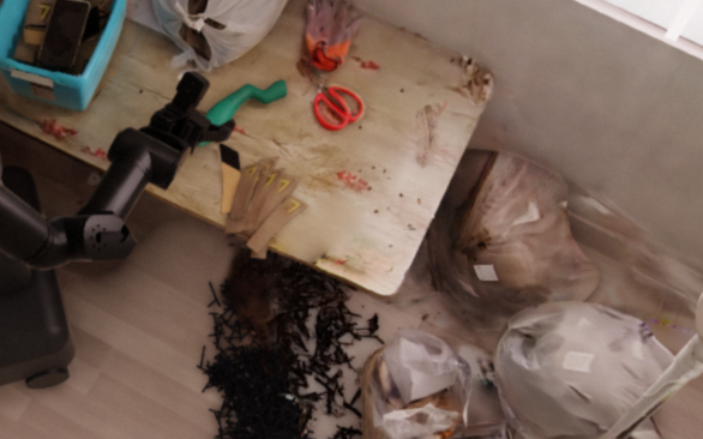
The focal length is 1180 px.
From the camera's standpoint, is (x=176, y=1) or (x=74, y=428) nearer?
(x=176, y=1)

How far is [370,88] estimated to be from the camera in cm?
257.8

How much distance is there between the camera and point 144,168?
6.982 ft

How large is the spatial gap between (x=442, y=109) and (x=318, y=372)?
71.7 centimetres

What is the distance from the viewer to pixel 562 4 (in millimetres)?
2321

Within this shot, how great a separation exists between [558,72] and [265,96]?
2.042ft

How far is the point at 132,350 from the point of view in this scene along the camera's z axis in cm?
282.9

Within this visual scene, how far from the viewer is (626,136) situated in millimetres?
2586

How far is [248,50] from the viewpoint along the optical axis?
2589 millimetres

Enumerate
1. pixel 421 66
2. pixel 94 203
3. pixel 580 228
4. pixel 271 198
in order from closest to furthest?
pixel 94 203
pixel 271 198
pixel 421 66
pixel 580 228

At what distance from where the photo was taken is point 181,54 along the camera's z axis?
255.6 centimetres

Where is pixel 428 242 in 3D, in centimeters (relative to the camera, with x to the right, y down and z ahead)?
(19.3, 5.8, 295.7)

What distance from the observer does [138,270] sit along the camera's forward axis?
2913 mm

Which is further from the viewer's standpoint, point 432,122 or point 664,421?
point 664,421

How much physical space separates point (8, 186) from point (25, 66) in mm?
458

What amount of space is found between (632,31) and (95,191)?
1064 mm

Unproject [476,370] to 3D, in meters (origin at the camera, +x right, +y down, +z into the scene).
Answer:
(0.304, 0.366, 2.888)
